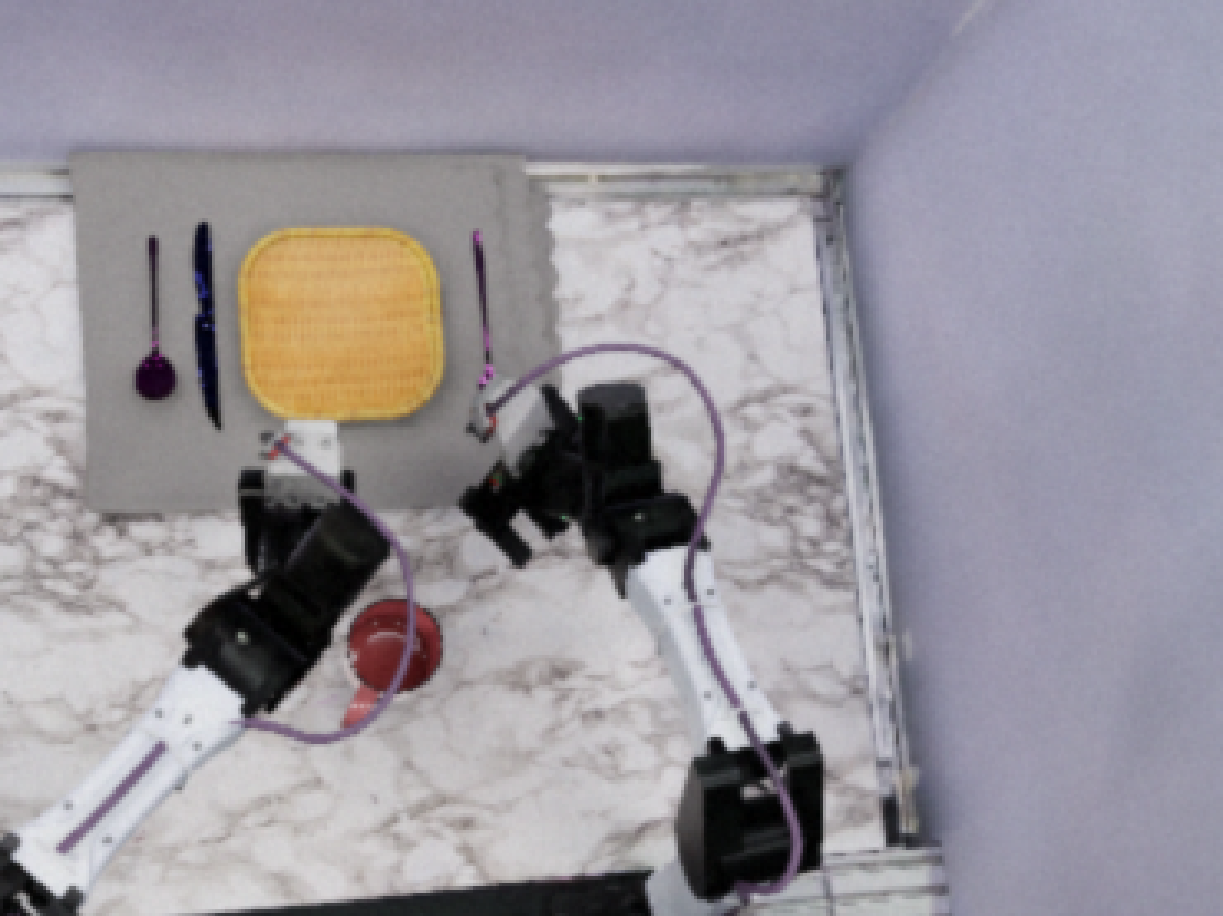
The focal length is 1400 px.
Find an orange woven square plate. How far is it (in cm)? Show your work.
Location: (381, 358)
Edge pixels: (238, 324), (442, 324)
Size in the image = 442 - 238 = 204 px
Actual size ≈ 20.2 cm
Distance = focal length * actual size / size in the image = 1400 * 20.2 / 204 = 138.6 cm
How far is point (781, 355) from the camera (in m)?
1.513
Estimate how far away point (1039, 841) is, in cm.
126.0
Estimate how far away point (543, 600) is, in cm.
142.2
